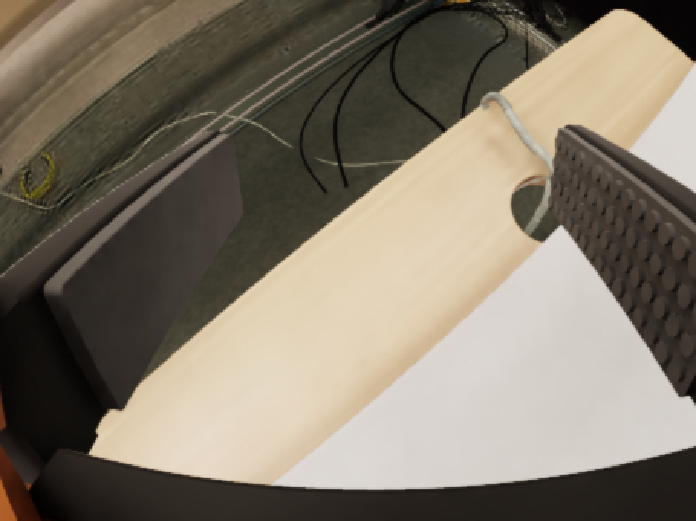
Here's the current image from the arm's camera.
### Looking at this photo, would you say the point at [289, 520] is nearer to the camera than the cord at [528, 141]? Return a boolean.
True

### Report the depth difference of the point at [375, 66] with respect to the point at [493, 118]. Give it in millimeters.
Approximately 782 millimetres

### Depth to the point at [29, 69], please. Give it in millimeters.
Approximately 1242 millimetres

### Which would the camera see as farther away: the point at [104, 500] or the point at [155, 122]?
The point at [155, 122]

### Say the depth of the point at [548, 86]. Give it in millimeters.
Approximately 287 millimetres

